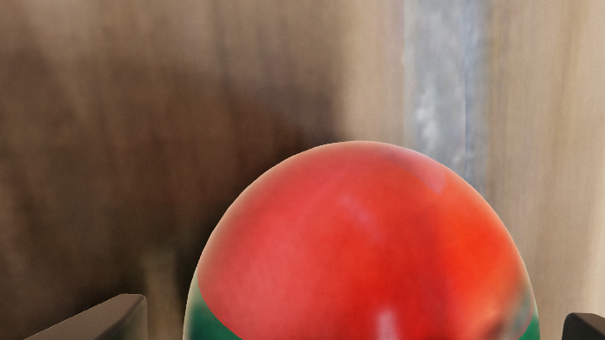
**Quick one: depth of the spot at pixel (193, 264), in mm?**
117

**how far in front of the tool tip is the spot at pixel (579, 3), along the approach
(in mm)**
59

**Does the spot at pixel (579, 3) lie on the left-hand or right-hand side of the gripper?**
right

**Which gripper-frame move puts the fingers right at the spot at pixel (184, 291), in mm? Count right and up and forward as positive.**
[-30, 3, 9]

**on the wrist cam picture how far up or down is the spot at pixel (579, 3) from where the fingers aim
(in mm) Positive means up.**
53

